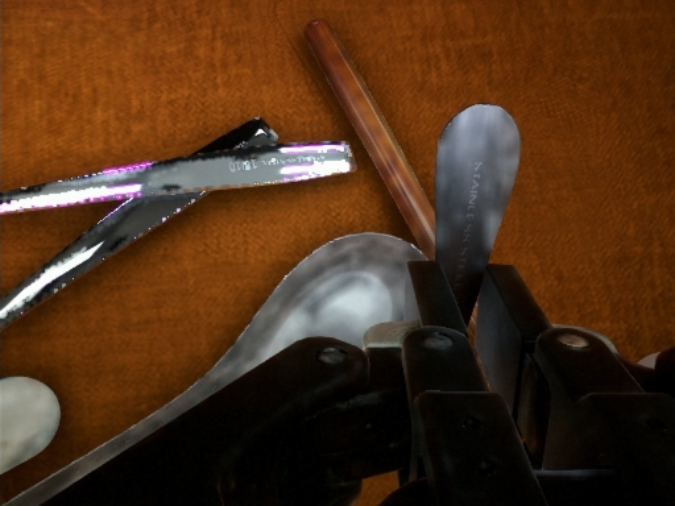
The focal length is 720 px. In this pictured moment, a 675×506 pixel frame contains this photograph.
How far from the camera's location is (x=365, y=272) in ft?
0.774

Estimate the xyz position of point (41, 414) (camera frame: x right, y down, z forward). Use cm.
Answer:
(-8.5, 4.6, 20.7)

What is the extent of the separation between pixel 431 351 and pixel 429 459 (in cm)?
3.2

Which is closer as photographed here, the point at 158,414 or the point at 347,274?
the point at 158,414

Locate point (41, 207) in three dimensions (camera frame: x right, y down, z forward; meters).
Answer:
(-0.091, -0.014, 0.222)

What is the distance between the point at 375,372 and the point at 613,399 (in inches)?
1.56

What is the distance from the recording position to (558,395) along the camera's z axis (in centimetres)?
11.3

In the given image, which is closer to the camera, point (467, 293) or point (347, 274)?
point (467, 293)

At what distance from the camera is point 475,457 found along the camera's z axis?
85 mm

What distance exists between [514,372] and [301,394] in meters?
0.048

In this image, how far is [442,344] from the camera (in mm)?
120

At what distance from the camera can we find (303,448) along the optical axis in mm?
122

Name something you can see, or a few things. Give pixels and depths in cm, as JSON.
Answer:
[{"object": "wooden spoon", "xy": [357, 111], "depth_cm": 25.4}]

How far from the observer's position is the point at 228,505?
0.104m

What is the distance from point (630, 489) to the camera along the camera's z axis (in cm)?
8.7

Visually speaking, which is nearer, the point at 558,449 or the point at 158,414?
the point at 558,449

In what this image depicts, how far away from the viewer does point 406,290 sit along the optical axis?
163mm
